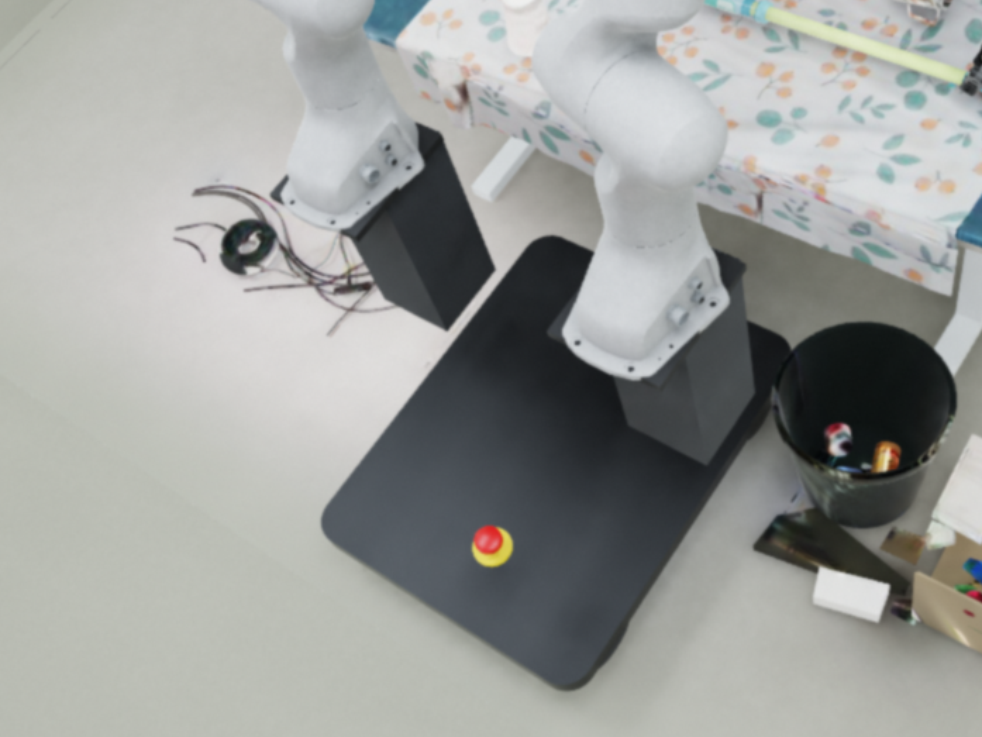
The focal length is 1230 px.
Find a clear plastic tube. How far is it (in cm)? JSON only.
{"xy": [736, 0], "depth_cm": 174.4}
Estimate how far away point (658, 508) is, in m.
2.01
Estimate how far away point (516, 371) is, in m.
2.20
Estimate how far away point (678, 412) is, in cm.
171.3
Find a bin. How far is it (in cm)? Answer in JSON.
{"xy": [909, 393], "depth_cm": 202.2}
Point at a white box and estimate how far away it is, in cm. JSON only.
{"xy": [875, 593], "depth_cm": 197.2}
